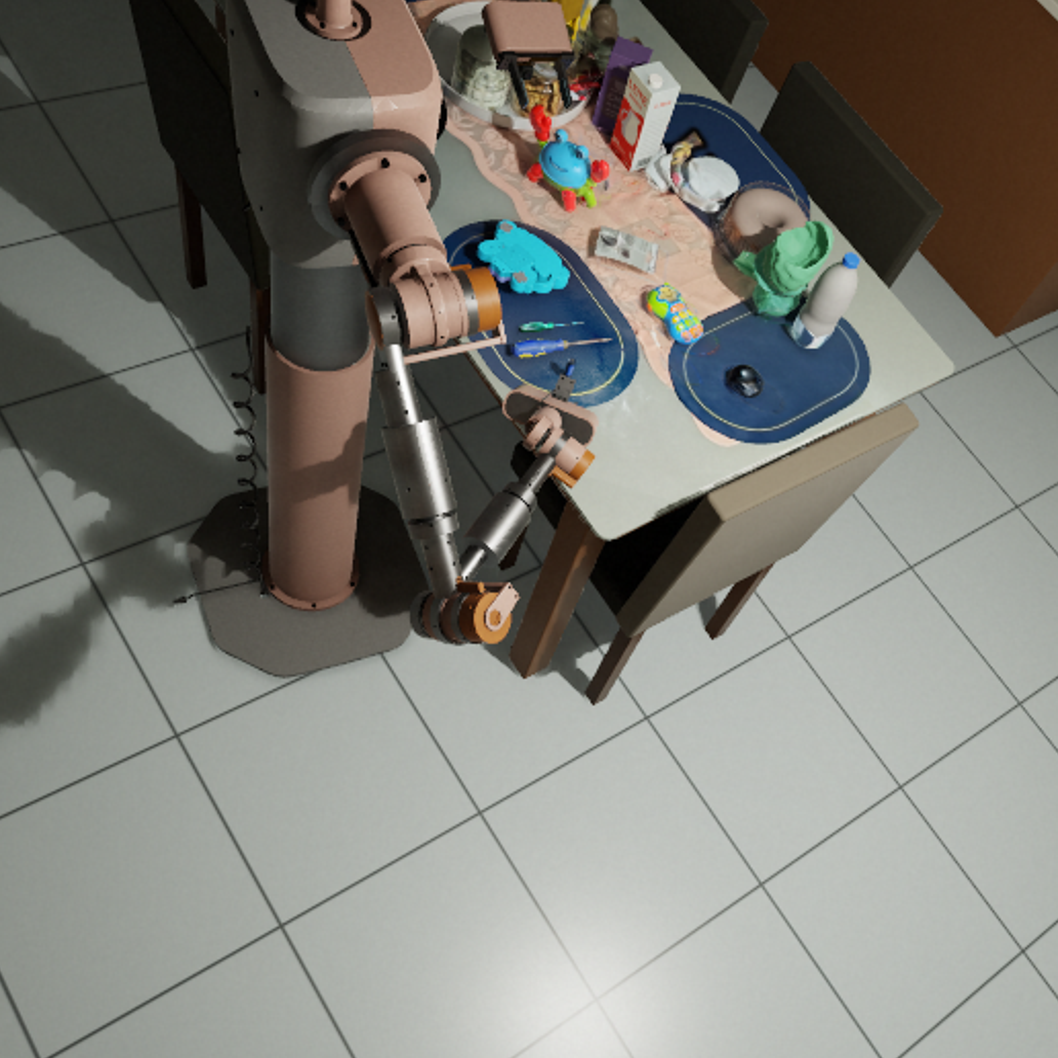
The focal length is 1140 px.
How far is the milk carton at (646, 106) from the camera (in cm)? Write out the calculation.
True size ~ 21.0 cm
Edge pixels: (626, 168), (660, 64)
Size in the image = sqrt((660 - 626)**2 + (168 - 64)**2) = 109 px
Distance from the camera = focal length * true size / size in the image = 1140 * 21.0 / 109 = 219.6 cm
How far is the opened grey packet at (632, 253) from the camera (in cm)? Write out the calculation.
True size ~ 12.0 cm
Edge pixels: (596, 241), (655, 261)
Size in the image = sqrt((655 - 596)**2 + (261 - 241)**2) = 62 px
Distance from the camera = focal length * true size / size in the image = 1140 * 12.0 / 62 = 220.6 cm
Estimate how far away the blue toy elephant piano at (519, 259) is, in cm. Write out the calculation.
True size ~ 14.7 cm
Edge pixels: (494, 238), (554, 288)
Size in the image = sqrt((554 - 494)**2 + (288 - 238)**2) = 78 px
Distance from the camera = focal length * true size / size in the image = 1140 * 14.7 / 78 = 214.8 cm
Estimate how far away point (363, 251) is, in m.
1.369
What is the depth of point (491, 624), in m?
1.385
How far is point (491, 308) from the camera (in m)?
1.342
